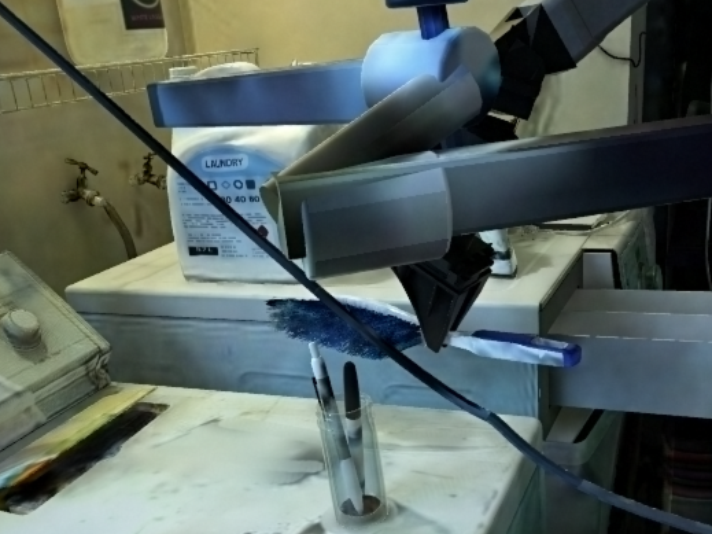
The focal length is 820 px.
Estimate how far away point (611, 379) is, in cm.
87.5
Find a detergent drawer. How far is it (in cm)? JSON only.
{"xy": [686, 375], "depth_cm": 83.9}
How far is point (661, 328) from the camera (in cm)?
91.2
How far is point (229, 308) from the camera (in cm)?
101.7
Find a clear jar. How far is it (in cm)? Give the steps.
Position in the image: (357, 444)
Edges: (325, 464), (381, 456)
Apparent size = √((381 − 325)² + (464 − 456)²) = 57 px
Real size ≈ 4.4 cm
Distance = focal length × real size / apparent size = 820 × 4.4 / 57 = 63.3 cm
